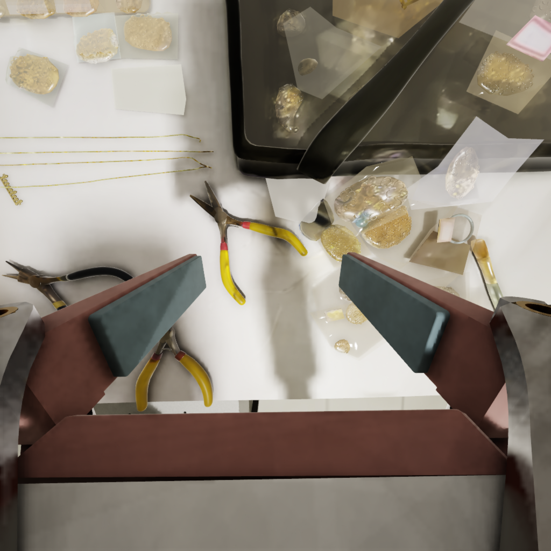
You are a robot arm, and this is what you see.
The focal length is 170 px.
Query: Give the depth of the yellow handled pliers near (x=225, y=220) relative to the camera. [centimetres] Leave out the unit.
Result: 16.9
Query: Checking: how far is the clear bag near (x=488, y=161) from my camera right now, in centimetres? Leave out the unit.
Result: 14.0
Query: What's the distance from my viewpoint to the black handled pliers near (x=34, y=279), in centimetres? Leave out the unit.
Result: 17.3
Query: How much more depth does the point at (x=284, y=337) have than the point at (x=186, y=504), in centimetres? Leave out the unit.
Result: 17.7
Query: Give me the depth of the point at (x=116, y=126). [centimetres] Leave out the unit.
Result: 16.7
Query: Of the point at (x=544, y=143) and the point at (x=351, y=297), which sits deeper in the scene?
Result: point at (x=544, y=143)
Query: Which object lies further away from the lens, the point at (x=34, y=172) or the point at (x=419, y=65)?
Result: point at (x=34, y=172)
